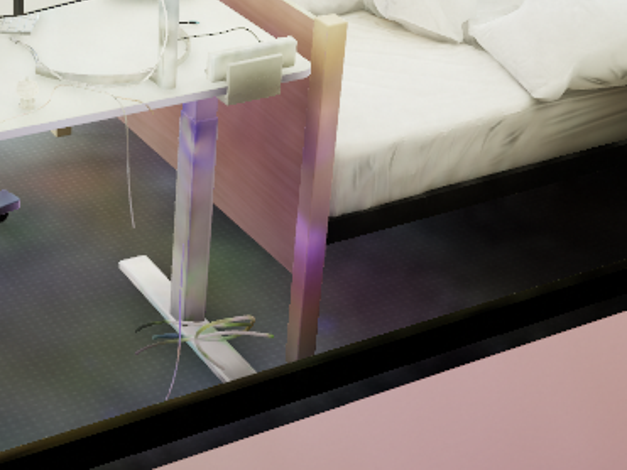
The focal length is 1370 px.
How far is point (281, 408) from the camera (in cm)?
357.0
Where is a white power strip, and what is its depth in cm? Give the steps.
Location: (244, 81)
Edges: (248, 44), (259, 99)
Apparent size = √((259 − 248)² + (99 − 44)²) = 56 px
Actual size ≈ 13.2 cm
Depth = focal length × actual size ÷ apparent size = 1370 × 13.2 ÷ 56 = 322.9 cm
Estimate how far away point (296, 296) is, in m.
3.615
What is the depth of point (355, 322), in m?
3.927
